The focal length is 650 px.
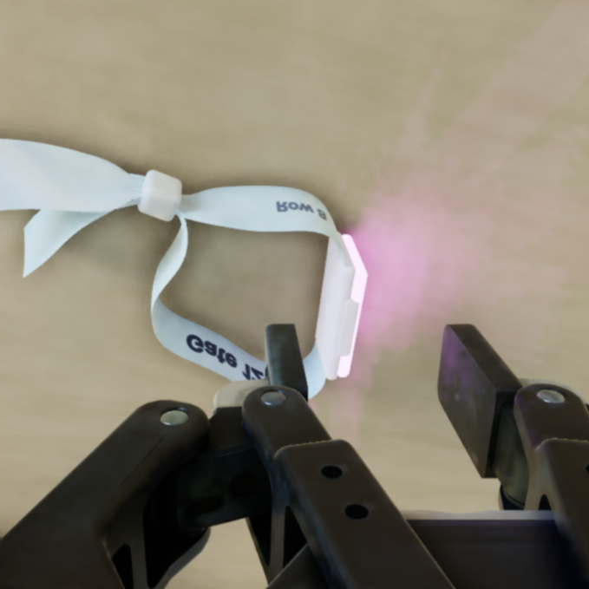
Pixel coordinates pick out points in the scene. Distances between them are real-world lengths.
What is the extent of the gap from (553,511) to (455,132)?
122 millimetres

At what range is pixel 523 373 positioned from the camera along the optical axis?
0.812ft

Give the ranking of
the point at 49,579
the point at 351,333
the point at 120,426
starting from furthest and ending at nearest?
the point at 351,333
the point at 120,426
the point at 49,579

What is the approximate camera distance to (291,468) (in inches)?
3.67

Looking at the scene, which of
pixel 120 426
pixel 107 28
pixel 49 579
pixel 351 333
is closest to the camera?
pixel 49 579

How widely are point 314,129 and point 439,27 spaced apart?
40 mm

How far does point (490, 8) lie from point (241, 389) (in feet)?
0.38

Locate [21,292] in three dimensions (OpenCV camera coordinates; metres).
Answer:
(-0.086, -0.001, 0.199)

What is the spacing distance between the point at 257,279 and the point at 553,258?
0.316ft

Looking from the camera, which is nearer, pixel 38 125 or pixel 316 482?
pixel 316 482

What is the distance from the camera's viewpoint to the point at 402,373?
0.24 m

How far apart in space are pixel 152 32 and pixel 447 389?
0.12 metres

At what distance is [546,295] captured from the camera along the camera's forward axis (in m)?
0.23

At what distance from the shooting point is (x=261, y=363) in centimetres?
22.4

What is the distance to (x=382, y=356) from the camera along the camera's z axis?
0.768 ft

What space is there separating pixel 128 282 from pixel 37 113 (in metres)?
0.06

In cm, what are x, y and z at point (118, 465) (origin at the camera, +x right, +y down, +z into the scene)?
(-2.8, 2.7, 9.9)

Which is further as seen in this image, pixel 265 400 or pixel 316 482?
pixel 265 400

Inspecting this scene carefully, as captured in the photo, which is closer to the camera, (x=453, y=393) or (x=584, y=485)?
(x=584, y=485)

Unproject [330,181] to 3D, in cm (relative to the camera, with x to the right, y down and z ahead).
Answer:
(1.0, -3.3, 19.2)

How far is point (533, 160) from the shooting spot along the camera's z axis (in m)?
0.20

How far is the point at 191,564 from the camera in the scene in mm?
294

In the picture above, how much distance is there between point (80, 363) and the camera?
218mm
